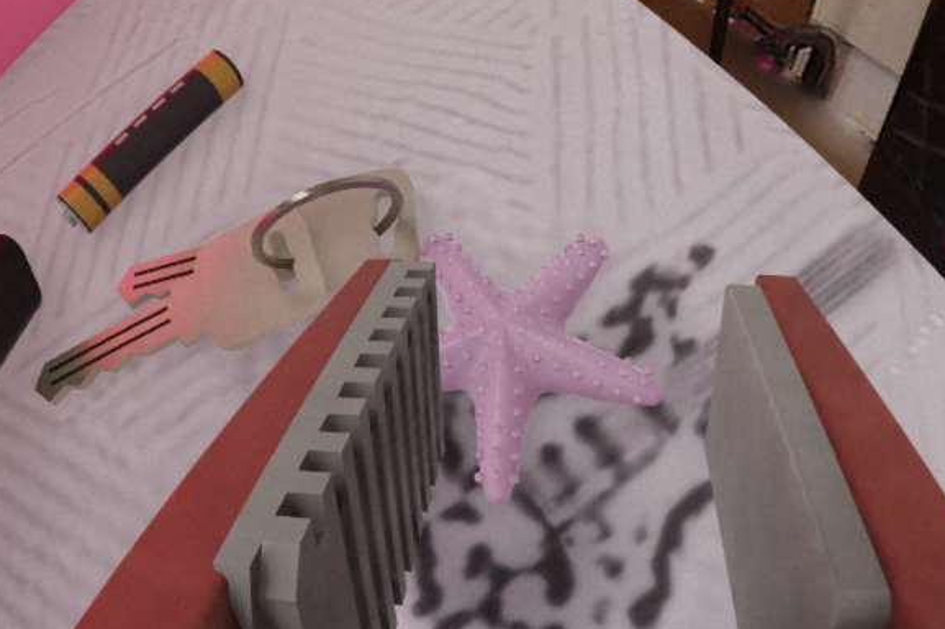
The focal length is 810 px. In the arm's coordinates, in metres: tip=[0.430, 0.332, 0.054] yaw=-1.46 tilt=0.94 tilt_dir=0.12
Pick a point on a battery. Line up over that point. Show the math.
Battery: at (108, 176)
Where the gripper would land: (575, 496)
Gap right in the image ≈ -0.090 m
Gap up in the image ≈ 0.052 m
Image right, in the arm's axes = (cos(yaw), sin(yaw)) = (cos(-1.46), sin(-1.46)) = (0.111, -0.994)
Image up, in the arm's axes = (-sin(yaw), cos(yaw)) = (0.994, 0.111)
Move = gap right * image right + gap up * image up = -0.090 * (0.111, -0.994) + 0.052 * (0.994, 0.111) = (0.042, 0.095) m
Goal = tip + move = (0.430, 0.332) + (0.042, 0.095) = (0.472, 0.427) m
Length of the move = sqrt(0.042^2 + 0.095^2) = 0.104 m
Already lined up (within 0.02 m)? 0.104 >= 0.02, so no
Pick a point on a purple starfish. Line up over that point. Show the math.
Purple starfish: at (498, 372)
Where the gripper would land: (575, 496)
Gap right in the image ≈ -0.011 m
Gap up in the image ≈ 0.015 m
Image right, in the arm's axes = (cos(yaw), sin(yaw)) = (cos(-1.46), sin(-1.46)) = (0.111, -0.994)
Image up, in the arm's axes = (-sin(yaw), cos(yaw)) = (0.994, 0.111)
Move = gap right * image right + gap up * image up = -0.011 * (0.111, -0.994) + 0.015 * (0.994, 0.111) = (0.014, 0.013) m
Goal = tip + move = (0.430, 0.332) + (0.014, 0.013) = (0.444, 0.345) m
Length of the move = sqrt(0.014^2 + 0.013^2) = 0.019 m
Already lined up (within 0.02 m)? 0.019 < 0.02, so yes
